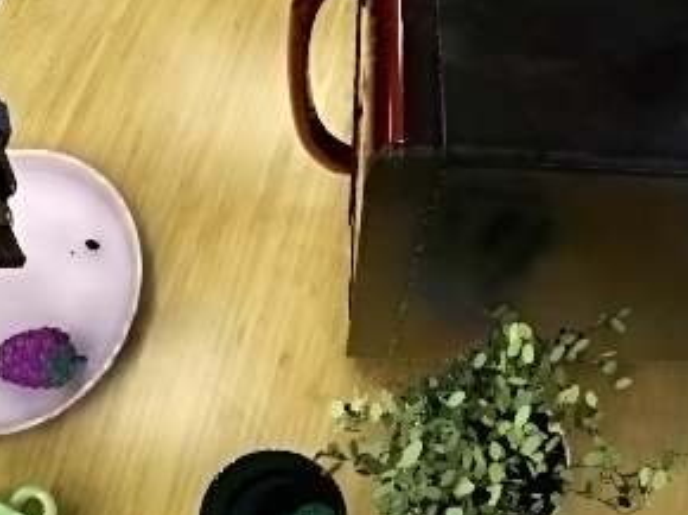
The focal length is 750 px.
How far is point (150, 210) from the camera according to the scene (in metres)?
0.597

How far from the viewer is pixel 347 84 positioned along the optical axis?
64.6 cm

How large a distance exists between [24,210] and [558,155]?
473mm

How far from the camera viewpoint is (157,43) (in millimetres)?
670

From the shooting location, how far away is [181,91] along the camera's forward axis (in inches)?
25.44

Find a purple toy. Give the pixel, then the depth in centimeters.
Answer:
(55, 369), 50.4 centimeters

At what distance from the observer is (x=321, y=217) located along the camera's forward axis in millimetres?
593

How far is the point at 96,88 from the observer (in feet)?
2.132

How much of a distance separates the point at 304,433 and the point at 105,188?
0.823 ft

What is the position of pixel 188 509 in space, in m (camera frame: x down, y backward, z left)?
(0.177, -0.500, 0.106)

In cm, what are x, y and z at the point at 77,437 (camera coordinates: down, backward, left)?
(13.5, -52.0, 19.4)

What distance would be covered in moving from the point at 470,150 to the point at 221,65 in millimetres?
433

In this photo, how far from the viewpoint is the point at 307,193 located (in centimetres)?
60.2

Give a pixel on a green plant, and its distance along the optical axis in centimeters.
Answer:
[461, 471], 36.2 centimeters

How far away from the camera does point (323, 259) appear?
0.578 m

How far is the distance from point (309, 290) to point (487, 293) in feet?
0.656
